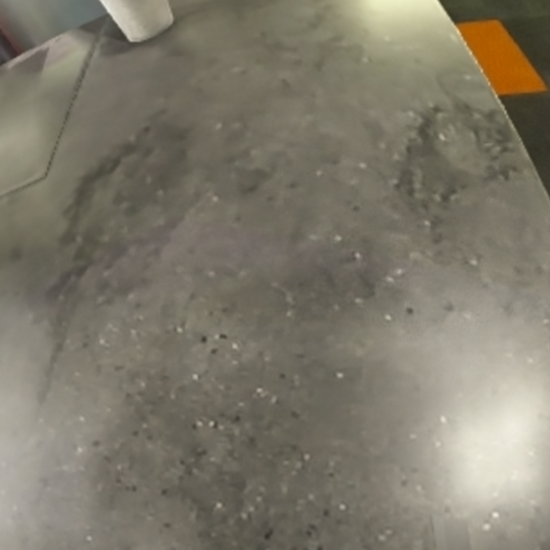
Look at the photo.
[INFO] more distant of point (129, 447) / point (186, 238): point (186, 238)
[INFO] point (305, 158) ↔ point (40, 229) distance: 0.219 meters
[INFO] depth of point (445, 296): 0.271 meters
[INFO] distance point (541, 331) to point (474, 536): 0.109 meters
